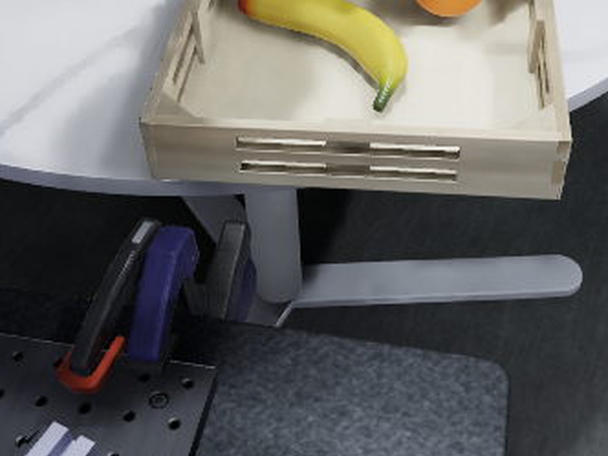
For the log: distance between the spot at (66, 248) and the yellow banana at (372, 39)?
Close to 1.1 m.

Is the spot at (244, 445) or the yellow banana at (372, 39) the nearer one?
the spot at (244, 445)

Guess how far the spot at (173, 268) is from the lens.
Close to 0.5 m.

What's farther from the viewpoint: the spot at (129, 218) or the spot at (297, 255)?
The spot at (129, 218) sits farther back.

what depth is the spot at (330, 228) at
1.6 m from the camera.

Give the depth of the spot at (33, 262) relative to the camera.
1.6 m, roughly.

